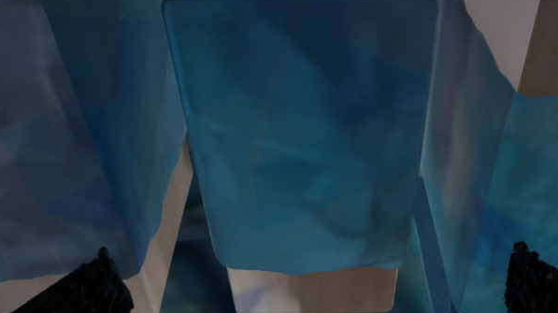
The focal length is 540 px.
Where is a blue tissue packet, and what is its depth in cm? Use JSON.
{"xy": [332, 175], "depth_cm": 15.8}
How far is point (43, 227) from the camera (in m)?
0.167
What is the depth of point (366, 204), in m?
0.166
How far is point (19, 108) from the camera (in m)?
0.139
